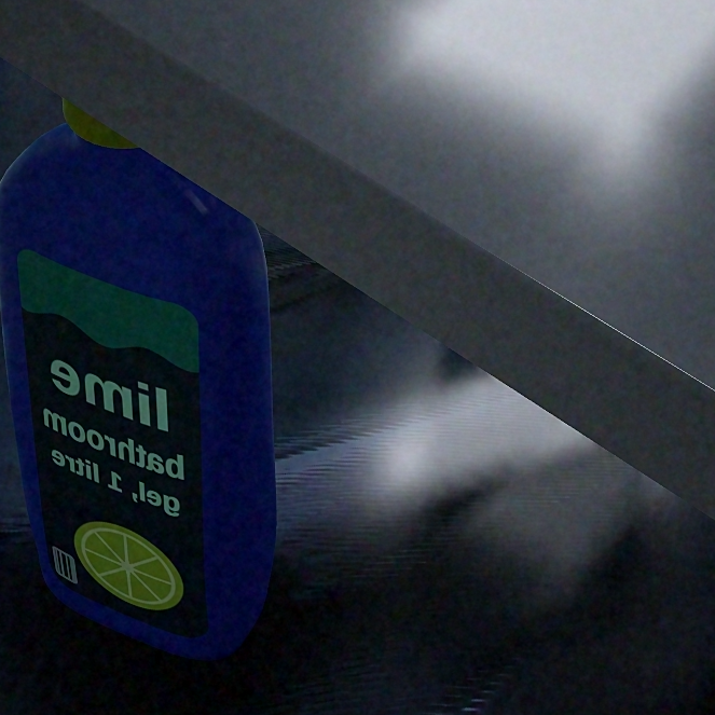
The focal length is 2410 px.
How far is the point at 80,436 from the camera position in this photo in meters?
0.826

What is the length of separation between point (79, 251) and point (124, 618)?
0.181 metres

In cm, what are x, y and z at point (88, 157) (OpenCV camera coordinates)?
(-8.2, -6.1, 74.0)

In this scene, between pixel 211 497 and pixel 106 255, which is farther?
pixel 211 497

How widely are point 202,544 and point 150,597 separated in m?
0.045

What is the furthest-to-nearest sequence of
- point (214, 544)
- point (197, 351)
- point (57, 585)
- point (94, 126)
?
1. point (57, 585)
2. point (214, 544)
3. point (197, 351)
4. point (94, 126)

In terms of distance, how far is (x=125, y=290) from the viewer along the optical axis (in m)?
0.763

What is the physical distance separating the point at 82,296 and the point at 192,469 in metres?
0.076

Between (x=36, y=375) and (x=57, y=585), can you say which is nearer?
(x=36, y=375)

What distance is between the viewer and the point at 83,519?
0.858 metres

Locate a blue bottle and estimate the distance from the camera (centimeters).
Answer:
(152, 457), 81.5 centimeters

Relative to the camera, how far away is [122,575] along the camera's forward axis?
87.0 cm

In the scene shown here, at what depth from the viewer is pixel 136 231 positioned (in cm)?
74.6

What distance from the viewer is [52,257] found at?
771 millimetres

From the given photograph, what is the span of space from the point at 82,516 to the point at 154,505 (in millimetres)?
38

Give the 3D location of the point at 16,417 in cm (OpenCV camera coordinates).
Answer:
(-12.0, 2.1, 84.7)

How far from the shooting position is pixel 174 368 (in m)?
0.780

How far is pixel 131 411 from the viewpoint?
31.62 inches
